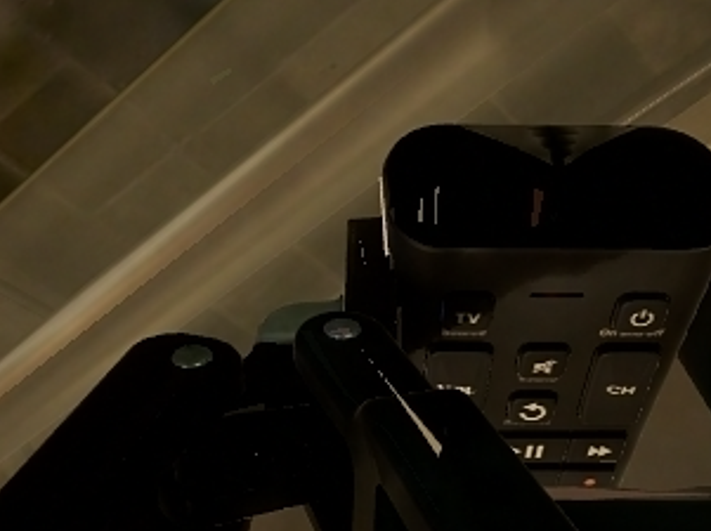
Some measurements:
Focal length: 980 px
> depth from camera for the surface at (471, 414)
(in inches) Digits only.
4
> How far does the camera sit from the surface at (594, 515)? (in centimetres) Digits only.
9
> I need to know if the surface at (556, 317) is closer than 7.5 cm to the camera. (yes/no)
no
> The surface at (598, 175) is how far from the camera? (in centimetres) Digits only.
14
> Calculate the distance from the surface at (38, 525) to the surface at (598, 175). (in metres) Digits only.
0.09
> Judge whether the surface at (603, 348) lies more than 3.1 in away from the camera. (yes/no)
yes
